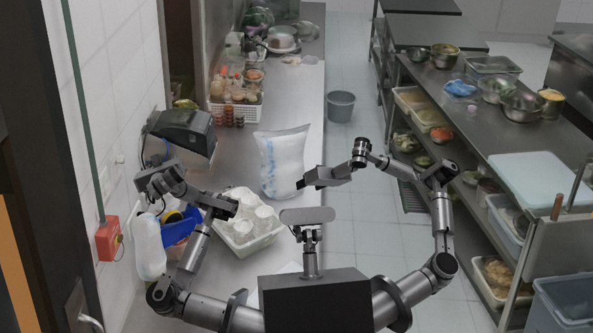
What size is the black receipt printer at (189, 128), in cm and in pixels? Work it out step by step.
Real size ≈ 22.2 cm
Endpoints: (159, 114), (215, 140)
Size in the image = √((215 − 159)² + (140 − 114)²) = 62 px
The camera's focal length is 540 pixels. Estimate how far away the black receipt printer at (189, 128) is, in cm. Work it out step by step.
Depth = focal length × real size / size in the image = 540 × 22.2 / 62 = 193.4 cm
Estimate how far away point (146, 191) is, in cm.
191.4
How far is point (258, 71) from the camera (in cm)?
328.8
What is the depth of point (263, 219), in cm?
204.6
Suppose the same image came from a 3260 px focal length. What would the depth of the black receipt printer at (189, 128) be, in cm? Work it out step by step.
Depth = focal length × real size / size in the image = 3260 × 22.2 / 62 = 1167.3 cm
